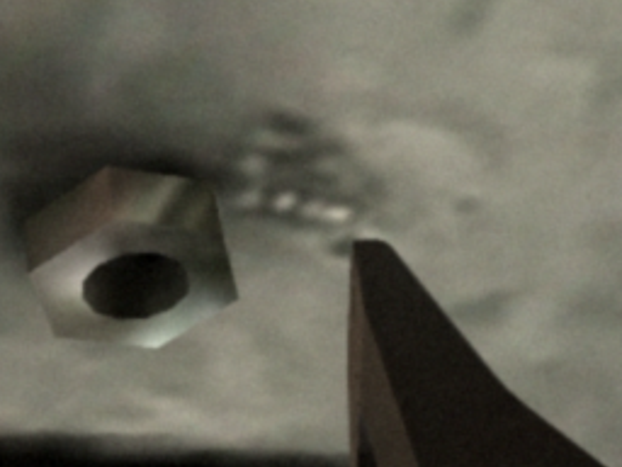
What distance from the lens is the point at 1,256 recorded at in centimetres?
14.0

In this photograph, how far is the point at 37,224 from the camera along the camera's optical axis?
0.433 feet

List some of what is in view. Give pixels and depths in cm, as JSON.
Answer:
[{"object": "nut", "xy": [161, 310], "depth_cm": 13.8}]

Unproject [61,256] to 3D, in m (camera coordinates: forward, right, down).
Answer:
(0.129, -0.022, 0.002)

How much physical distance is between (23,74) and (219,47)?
0.054ft

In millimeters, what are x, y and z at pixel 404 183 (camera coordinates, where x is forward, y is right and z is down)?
(138, 9, -5)

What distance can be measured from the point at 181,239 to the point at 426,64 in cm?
2.6

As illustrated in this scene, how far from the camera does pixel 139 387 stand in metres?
0.159

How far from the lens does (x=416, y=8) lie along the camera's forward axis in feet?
0.398

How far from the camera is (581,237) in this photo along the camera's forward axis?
147 mm

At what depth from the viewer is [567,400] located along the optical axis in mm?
170

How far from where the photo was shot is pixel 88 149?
0.130 metres

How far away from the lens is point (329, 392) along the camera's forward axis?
0.164 metres

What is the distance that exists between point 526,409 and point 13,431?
0.085 m
